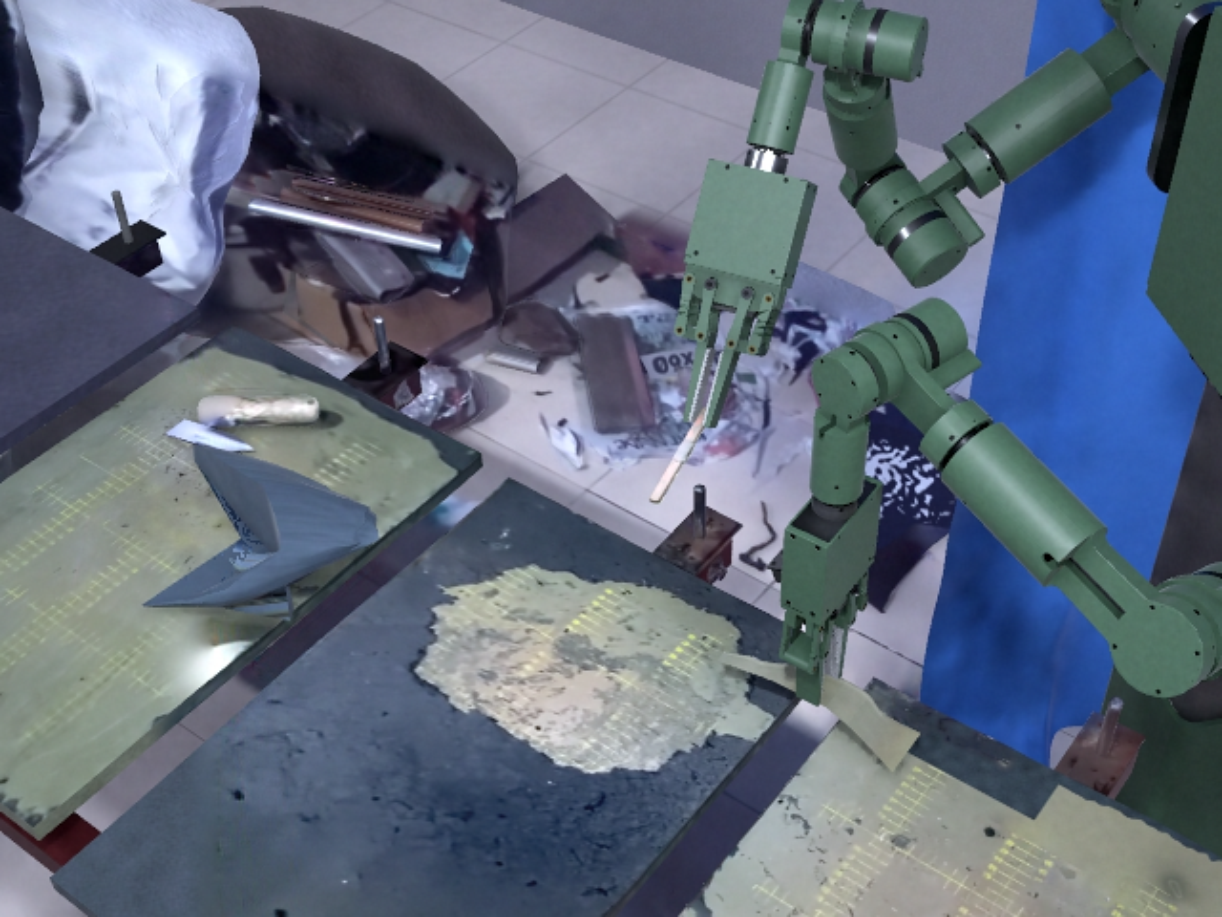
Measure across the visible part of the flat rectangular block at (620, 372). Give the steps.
True size ~ 11.2 cm
Opposite edges: (588, 379), (641, 369)
Apparent size = sqrt((641 - 588)**2 + (379 - 369)**2) = 54 px
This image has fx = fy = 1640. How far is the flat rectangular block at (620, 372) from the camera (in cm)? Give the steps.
Distance = focal length * true size / apparent size = 1640 * 11.2 / 54 = 340.1 cm
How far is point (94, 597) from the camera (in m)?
1.68
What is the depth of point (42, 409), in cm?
190.5
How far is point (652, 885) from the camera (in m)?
2.48
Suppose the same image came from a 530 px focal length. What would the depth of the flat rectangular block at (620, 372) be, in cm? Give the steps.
Distance = focal length * true size / apparent size = 530 * 11.2 / 54 = 109.9 cm
